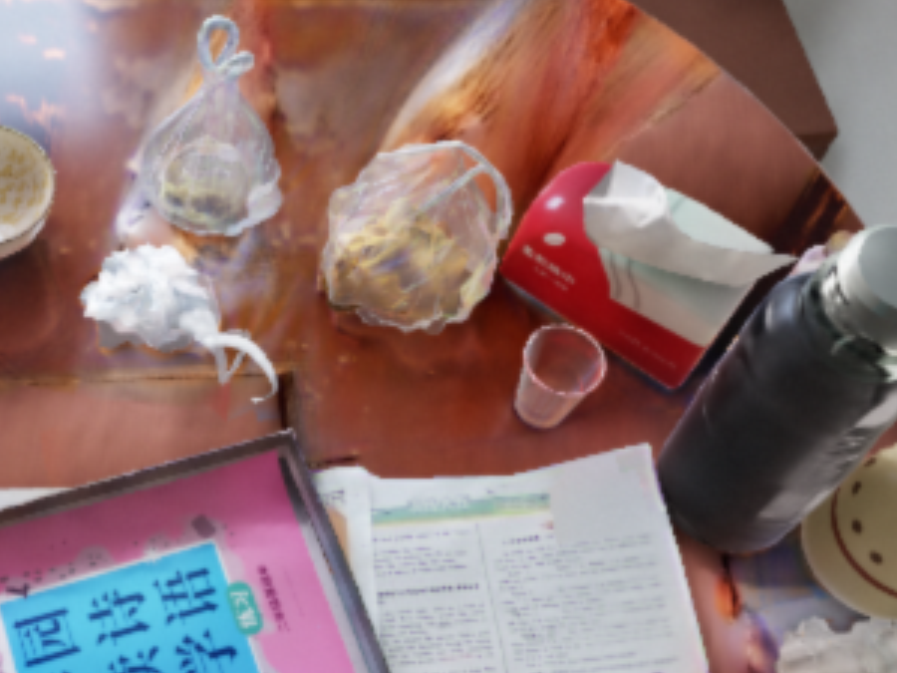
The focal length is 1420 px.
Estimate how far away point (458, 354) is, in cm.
114.1
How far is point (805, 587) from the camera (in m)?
1.069
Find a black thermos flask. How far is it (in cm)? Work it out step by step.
Location: (719, 489)
Opposite edges: (711, 372), (846, 475)
Size in pixels = sqrt((846 - 711)^2 + (475 - 372)^2) = 170 px
Actual size: about 11.1 cm
Distance = focal length * actual size / size in pixels = 1420 * 11.1 / 170 = 92.7 cm
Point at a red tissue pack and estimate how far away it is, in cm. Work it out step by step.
Location: (665, 300)
Opposite edges: (540, 194), (727, 319)
Size in pixels = sqrt((727 - 540)^2 + (319 - 194)^2) = 225 px
Actual size: about 17.2 cm
Distance = focal length * actual size / size in pixels = 1420 * 17.2 / 225 = 108.6 cm
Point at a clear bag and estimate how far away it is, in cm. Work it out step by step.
Location: (438, 222)
Opposite edges: (403, 328), (429, 143)
Size in pixels = sqrt((429 - 403)^2 + (328 - 143)^2) = 187 px
Actual size: about 14.4 cm
Distance = focal length * actual size / size in pixels = 1420 * 14.4 / 187 = 109.3 cm
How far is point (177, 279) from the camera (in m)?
1.102
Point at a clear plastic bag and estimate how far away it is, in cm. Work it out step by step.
Location: (219, 177)
Opposite edges: (146, 144), (259, 118)
Size in pixels = sqrt((259 - 146)^2 + (144 - 118)^2) = 116 px
Actual size: about 9.3 cm
Distance = focal length * actual size / size in pixels = 1420 * 9.3 / 116 = 113.8 cm
